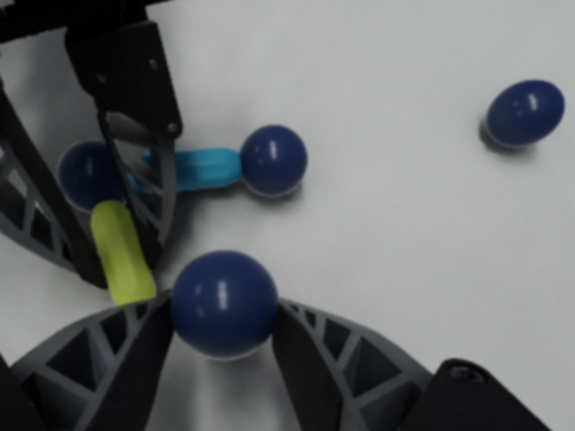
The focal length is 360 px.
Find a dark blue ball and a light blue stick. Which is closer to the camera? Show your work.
Dark blue ball: pixel (238, 312), depth ≈ 9.9 cm
Light blue stick: pixel (207, 172), depth ≈ 17.2 cm
Depths: 9.9 < 17.2
Closer to the camera: dark blue ball
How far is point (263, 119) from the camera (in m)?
0.214
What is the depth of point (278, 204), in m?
0.195
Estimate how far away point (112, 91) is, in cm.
10.2
